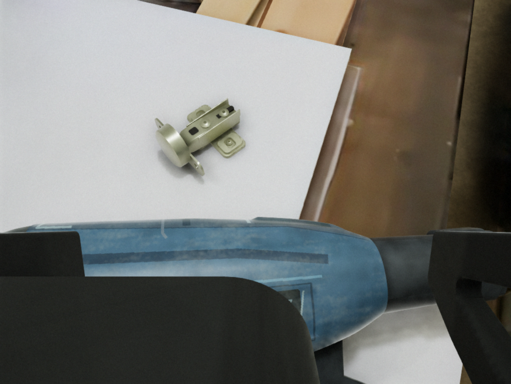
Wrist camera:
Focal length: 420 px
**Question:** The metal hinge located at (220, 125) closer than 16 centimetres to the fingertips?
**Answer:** No

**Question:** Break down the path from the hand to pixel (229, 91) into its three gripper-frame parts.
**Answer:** 2.2 centimetres left, 2.4 centimetres up, 26.8 centimetres forward

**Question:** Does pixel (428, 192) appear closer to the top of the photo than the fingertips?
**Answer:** Yes

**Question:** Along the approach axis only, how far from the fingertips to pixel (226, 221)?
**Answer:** 11.2 centimetres

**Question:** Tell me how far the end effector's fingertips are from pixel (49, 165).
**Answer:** 27.0 centimetres

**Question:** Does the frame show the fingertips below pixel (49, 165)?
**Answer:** Yes

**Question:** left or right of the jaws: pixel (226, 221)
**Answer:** Left

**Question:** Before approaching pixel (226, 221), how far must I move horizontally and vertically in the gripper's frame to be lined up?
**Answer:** 1.6 centimetres left, 3.3 centimetres down

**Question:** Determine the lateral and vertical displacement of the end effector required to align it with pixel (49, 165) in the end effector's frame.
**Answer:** 15.8 centimetres left, 2.7 centimetres down

